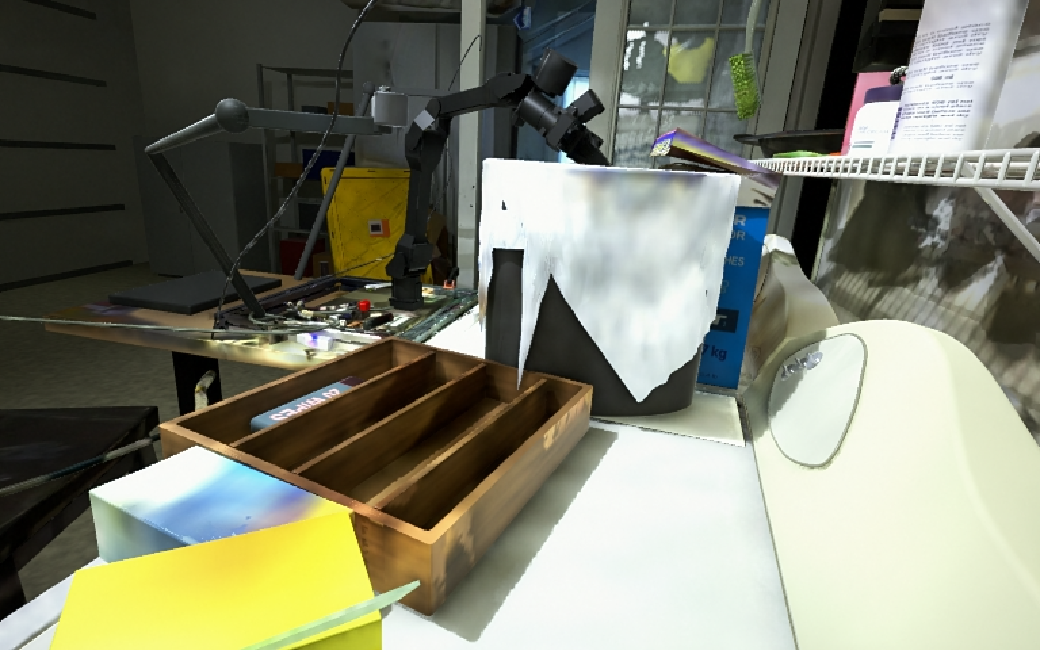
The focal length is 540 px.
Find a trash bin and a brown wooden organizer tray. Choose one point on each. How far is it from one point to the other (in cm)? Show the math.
Trash bin: at (634, 249), depth ≈ 53.9 cm
Brown wooden organizer tray: at (459, 438), depth ≈ 53.3 cm
Gap across the image ≈ 25.3 cm
Depth gap = 53.9 - 53.3 = 0.6 cm
Distance = √(gap across the image² + depth gap²) = √(25.3² + 0.6²) = 25.3 cm
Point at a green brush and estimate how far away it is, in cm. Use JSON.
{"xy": [748, 109], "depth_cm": 120.9}
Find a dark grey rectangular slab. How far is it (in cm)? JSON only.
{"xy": [205, 298], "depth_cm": 135.3}
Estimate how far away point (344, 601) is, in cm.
20.9
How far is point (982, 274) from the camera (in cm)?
87.6
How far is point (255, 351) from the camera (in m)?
1.123
